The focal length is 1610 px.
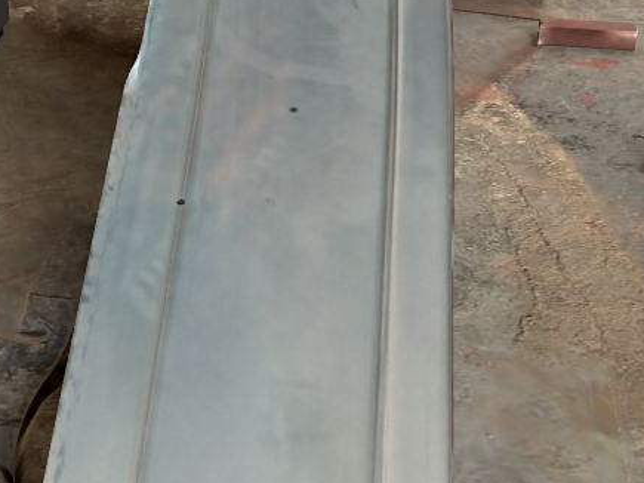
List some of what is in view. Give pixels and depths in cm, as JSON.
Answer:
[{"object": "brown rectangular plate", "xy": [483, 5], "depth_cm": 196.2}, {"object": "reddish square metal tube", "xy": [626, 34], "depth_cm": 185.9}]

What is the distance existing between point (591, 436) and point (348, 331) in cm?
30.1

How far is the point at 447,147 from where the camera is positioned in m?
1.20

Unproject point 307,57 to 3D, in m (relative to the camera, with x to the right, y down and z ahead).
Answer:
(-0.012, -0.144, 1.276)

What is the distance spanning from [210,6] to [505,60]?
0.60 meters

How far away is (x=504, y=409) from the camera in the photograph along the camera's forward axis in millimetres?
1310

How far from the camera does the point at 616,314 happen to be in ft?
4.69

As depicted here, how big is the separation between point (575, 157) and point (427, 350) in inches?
25.48

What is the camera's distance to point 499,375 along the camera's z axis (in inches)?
53.09

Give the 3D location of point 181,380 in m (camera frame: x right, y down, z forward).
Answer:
(-0.092, 0.090, 1.045)

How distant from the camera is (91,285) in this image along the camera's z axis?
1097 millimetres

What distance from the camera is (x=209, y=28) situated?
130.5cm

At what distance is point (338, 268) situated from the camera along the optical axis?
3.659 feet

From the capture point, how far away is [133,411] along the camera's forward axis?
102.6cm
